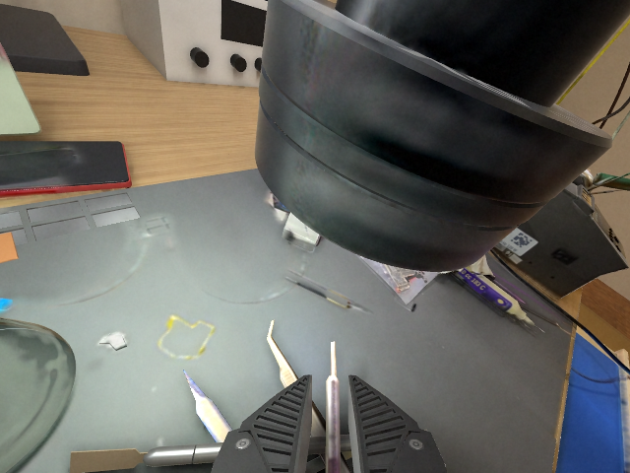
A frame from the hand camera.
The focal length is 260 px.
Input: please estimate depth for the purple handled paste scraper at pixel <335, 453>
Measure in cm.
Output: 13.4 centimetres
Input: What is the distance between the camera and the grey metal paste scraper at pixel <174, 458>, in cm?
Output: 12.7 centimetres
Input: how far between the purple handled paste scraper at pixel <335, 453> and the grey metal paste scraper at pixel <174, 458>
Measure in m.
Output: 0.078 metres
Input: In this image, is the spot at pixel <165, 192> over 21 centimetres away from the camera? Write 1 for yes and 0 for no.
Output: 1
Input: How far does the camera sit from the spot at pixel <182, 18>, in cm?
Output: 40.4 centimetres
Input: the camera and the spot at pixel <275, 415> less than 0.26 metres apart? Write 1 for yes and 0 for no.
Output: 1
